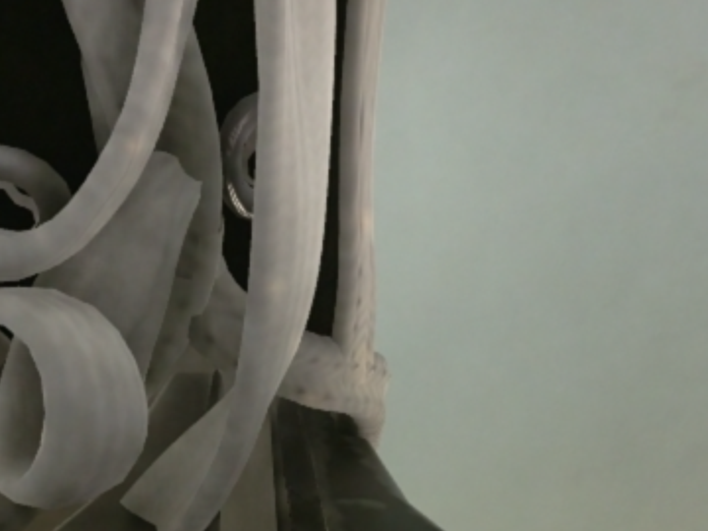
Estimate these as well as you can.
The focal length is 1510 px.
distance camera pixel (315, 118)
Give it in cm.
8.8 cm
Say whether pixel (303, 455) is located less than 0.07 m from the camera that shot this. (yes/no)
no
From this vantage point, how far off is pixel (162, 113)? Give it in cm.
8.5 cm
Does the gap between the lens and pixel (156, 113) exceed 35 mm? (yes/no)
yes
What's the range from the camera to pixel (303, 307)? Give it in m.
0.092 m
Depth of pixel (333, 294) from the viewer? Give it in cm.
11.1 cm
